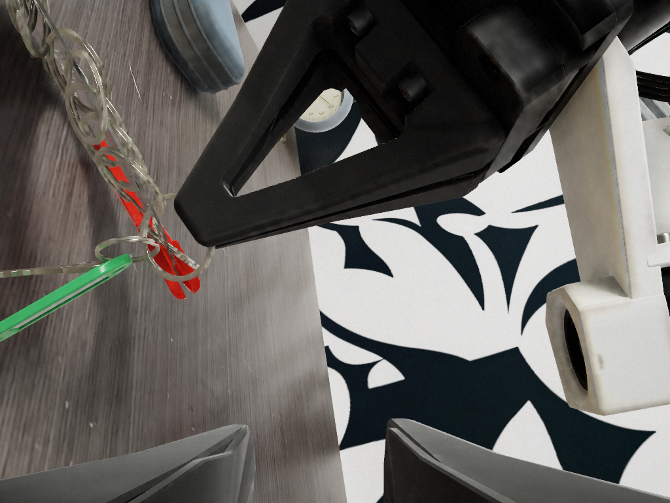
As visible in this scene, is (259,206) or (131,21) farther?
(131,21)

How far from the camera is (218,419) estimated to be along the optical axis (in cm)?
35.9

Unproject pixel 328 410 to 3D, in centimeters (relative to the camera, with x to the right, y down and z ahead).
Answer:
(-0.5, 13.7, 59.2)

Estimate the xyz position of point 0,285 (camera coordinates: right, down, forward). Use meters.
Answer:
(-0.110, 0.011, 0.228)

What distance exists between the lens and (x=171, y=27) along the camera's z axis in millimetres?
480

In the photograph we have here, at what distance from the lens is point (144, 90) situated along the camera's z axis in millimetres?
427

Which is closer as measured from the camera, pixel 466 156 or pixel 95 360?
pixel 466 156

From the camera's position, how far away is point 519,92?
0.139m

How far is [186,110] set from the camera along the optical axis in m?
0.494

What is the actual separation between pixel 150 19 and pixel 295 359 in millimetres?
273

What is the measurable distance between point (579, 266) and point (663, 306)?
39mm

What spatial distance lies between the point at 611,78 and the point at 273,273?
0.431 m

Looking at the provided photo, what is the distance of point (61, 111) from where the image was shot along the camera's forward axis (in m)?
0.312

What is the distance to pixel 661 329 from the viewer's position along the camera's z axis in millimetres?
156

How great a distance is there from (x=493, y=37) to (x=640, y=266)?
6.2cm

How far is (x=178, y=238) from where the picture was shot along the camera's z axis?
0.394 m

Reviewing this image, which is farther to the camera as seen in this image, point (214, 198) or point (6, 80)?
point (6, 80)
